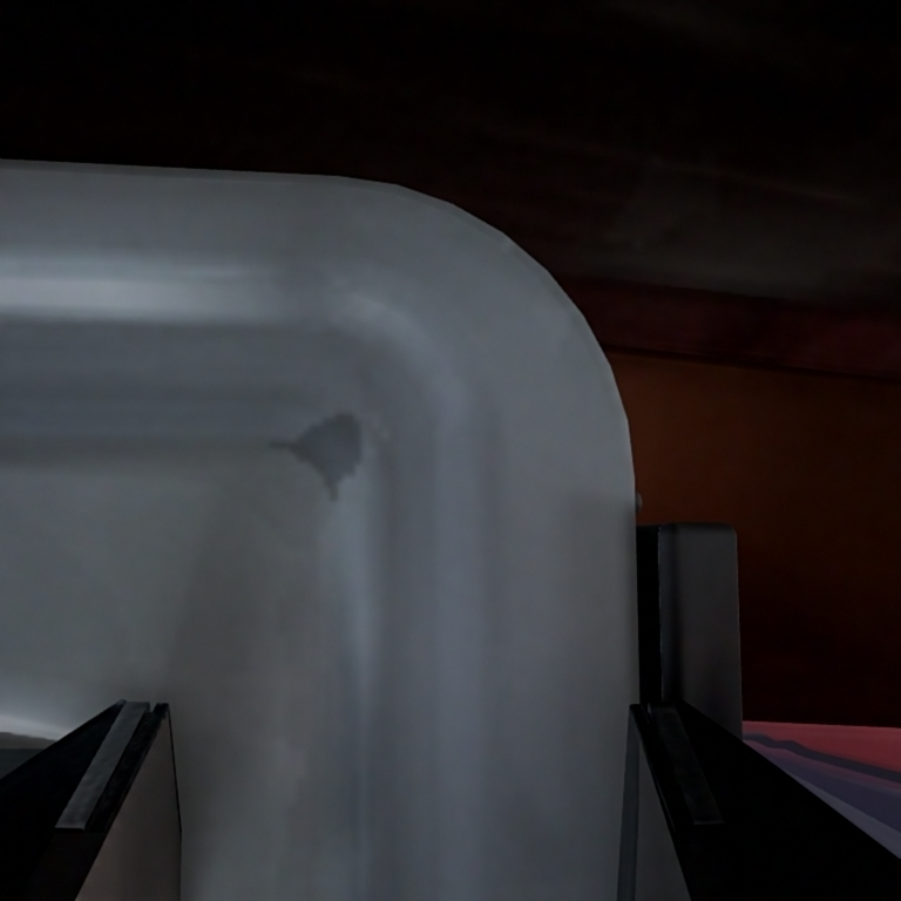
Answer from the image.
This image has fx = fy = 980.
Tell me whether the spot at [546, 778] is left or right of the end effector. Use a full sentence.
In the photo, the spot at [546, 778] is found to the right of the gripper.
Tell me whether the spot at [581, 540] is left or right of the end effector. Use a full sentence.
In the photo, the spot at [581, 540] is found to the right of the gripper.
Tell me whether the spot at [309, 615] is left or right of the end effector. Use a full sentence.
In the photo, the spot at [309, 615] is found to the left of the gripper.
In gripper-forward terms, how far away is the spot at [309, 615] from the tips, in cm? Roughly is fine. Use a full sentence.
Along where the gripper points, the separation between its tips and the spot at [309, 615] is 1 cm.
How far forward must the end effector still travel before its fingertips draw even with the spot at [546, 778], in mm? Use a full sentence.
In the gripper's forward direction, the gap from the tips to the spot at [546, 778] measures 6 mm.
